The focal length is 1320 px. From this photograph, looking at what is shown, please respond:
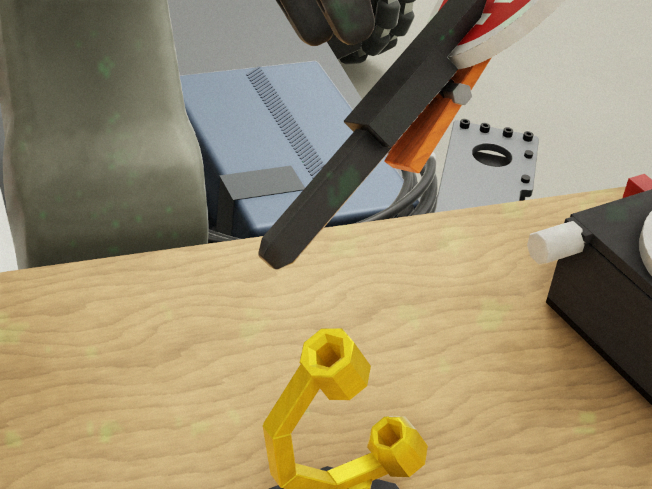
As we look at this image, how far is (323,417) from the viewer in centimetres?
38.5

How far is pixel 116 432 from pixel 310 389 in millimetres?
102

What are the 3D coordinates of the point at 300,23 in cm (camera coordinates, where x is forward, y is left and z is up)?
(33.7, 0.6, 5.6)

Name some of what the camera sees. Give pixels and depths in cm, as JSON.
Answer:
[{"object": "yellow branching stand", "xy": [321, 363], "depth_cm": 29.3}]

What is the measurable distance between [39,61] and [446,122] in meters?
0.387

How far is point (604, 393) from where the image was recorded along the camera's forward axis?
1.335ft

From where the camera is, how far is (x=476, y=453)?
381mm

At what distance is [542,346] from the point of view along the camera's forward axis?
421 mm

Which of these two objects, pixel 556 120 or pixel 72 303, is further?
pixel 556 120

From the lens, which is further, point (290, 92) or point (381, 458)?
point (290, 92)

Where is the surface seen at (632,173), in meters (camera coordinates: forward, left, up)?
(1.172, -0.272, 0.063)

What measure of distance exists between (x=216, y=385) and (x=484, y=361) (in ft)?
0.279

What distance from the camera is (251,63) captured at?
980 mm

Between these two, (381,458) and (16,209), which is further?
(16,209)

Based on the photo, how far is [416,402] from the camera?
1.294 ft

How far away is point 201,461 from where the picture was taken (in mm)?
367

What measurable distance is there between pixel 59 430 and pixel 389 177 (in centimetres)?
43.1

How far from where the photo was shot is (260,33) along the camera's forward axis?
1.017m
